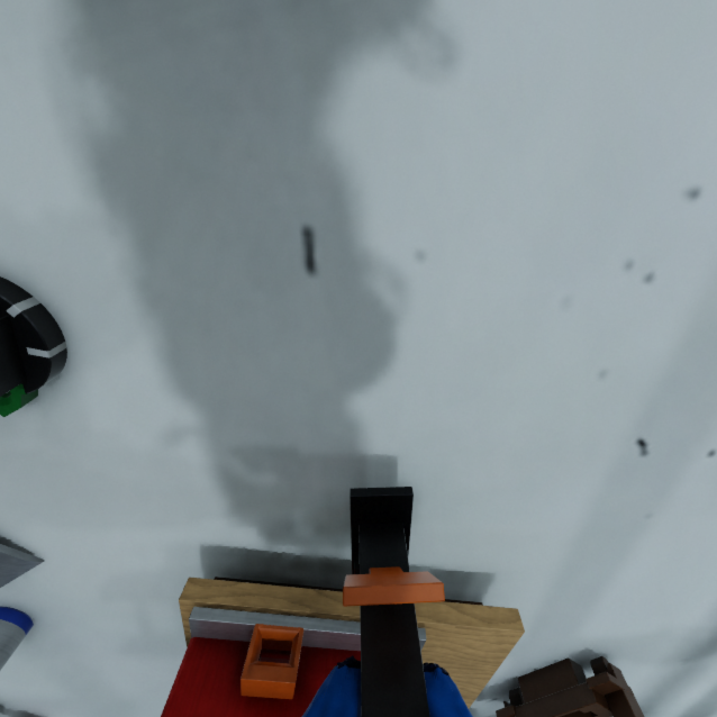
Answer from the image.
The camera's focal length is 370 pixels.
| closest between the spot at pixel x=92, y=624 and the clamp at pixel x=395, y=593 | clamp at pixel x=395, y=593 |
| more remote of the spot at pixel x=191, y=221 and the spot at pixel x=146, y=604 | spot at pixel x=146, y=604 |
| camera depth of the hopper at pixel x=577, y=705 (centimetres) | 20 |
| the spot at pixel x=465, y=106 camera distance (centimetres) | 9 |
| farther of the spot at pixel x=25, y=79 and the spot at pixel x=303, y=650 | spot at pixel x=303, y=650 |
